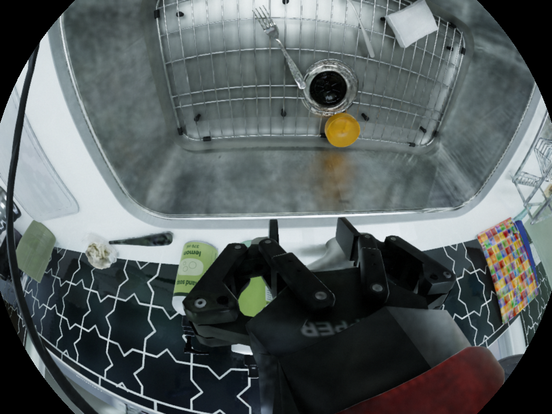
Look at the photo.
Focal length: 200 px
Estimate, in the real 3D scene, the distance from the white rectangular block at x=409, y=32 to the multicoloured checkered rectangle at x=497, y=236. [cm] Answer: I get 65.9cm.
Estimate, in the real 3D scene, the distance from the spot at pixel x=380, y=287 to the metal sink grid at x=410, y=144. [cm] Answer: I get 51.6cm.
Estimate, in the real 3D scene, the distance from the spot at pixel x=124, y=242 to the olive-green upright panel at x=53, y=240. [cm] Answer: I get 36.4cm.
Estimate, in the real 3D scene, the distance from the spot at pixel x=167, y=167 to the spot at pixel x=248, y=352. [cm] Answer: I get 35.9cm.
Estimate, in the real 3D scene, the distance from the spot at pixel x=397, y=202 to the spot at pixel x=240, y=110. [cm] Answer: I get 37.5cm.
